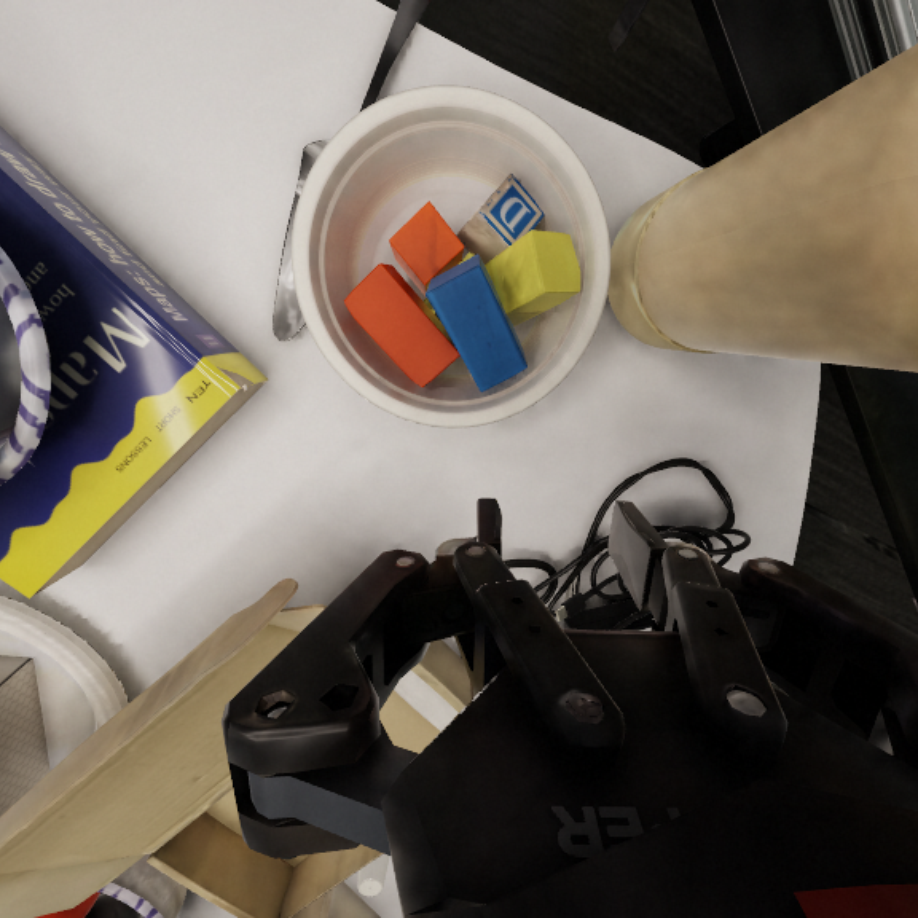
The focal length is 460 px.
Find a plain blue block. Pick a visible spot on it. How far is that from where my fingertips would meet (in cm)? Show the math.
Where the fingertips would meet: pixel (553, 523), depth: about 17.2 cm
Plain blue block: pixel (498, 357), depth: about 24.4 cm
Ahead = object depth - fingertip depth = 24.4 - 17.2 = 7.2 cm
Right of the fingertips: about -1.8 cm
Down from the fingertips: about -7.7 cm
Straight-line distance = sqrt(ahead^2 + right^2 + down^2) = sqrt(7.2^2 + (-1.8)^2 + (-7.7)^2) = 10.7 cm
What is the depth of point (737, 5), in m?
0.251
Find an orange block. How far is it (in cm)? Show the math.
Position in the image: (421, 246)
Edges: (403, 268), (451, 228)
Size in pixels = sqrt((451 - 403)^2 + (268 - 228)^2) = 62 px
Real size: about 3.3 cm
Depth = focal length * real size / size in pixels = 460 * 3.3 / 62 = 24.5 cm
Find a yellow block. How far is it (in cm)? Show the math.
Position in the image: (525, 278)
Edges: (519, 237), (554, 307)
Size in pixels = sqrt((554 - 519)^2 + (307 - 237)^2) = 78 px
Real size: about 4.2 cm
Depth = focal length * real size / size in pixels = 460 * 4.2 / 78 = 24.8 cm
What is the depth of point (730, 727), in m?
0.067
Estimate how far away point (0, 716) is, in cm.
30.9
